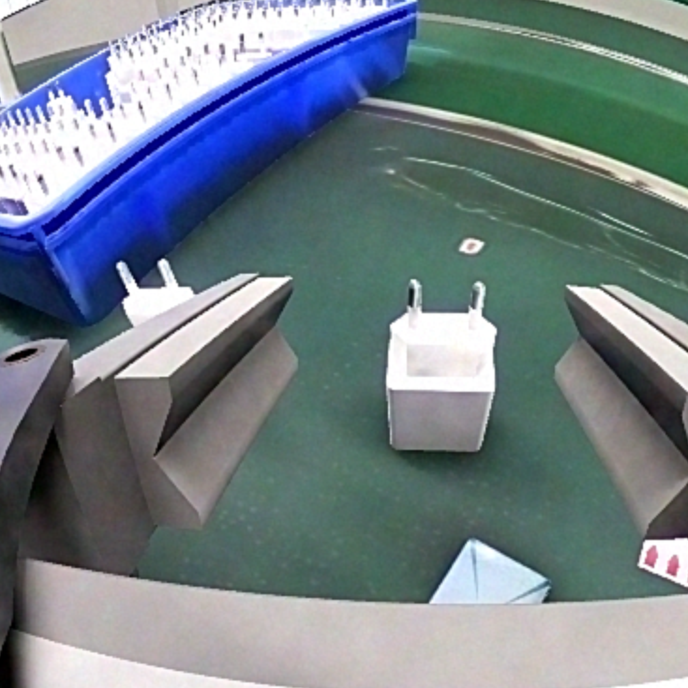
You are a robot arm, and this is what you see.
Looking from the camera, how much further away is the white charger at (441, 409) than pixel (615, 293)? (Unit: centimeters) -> 8.8
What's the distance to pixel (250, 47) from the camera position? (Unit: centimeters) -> 44.0
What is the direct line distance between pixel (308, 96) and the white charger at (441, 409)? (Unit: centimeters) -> 31.0
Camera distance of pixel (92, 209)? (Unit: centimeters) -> 23.8
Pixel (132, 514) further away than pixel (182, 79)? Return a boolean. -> false
